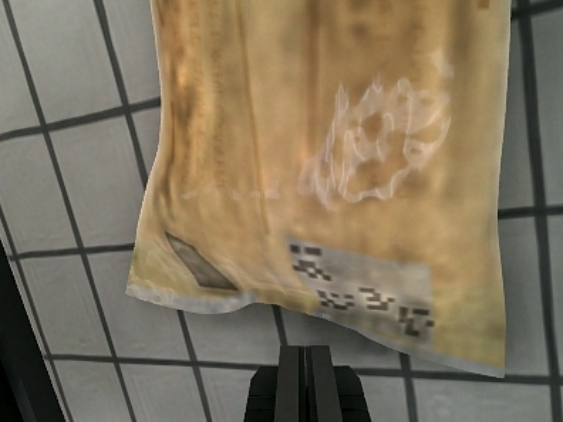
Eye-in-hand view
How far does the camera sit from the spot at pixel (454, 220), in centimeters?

About 7.4 centimeters.

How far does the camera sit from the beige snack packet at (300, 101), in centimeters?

About 7.0 centimeters.

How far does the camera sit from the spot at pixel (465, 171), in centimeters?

About 7.1 centimeters.

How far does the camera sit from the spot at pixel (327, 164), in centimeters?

About 7.2 centimeters.

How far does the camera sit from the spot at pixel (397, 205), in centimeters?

About 7.2 centimeters.

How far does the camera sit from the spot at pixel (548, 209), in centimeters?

About 9.0 centimeters.

